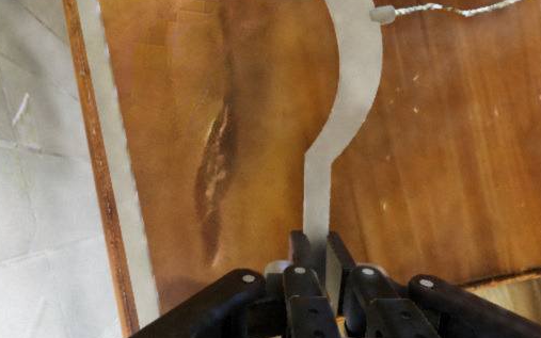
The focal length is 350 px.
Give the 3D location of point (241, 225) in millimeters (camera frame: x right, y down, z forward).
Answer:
(-18, 34, 211)

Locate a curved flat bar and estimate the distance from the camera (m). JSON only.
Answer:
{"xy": [353, 66], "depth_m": 0.170}

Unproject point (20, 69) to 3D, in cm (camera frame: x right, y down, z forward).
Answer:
(-21.4, -8.5, 29.6)

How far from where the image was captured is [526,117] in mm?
233

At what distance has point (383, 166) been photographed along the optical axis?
0.728ft

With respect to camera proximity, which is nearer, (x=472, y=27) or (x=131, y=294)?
(x=131, y=294)

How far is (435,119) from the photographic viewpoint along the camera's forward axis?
22.7cm

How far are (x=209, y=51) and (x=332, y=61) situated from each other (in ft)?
0.252

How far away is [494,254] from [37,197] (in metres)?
0.318

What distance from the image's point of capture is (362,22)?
17.3 cm

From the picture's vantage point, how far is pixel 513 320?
0.332ft

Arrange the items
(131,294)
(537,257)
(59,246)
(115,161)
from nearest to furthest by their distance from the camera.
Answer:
(115,161) < (131,294) < (537,257) < (59,246)

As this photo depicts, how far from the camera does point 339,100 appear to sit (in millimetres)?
167

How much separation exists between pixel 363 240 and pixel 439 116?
0.093 meters

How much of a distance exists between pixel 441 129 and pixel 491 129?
33 millimetres

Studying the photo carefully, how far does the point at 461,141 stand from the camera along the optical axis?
0.228 m

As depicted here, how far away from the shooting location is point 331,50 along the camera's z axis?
0.224 meters

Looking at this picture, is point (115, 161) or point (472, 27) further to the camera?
point (472, 27)
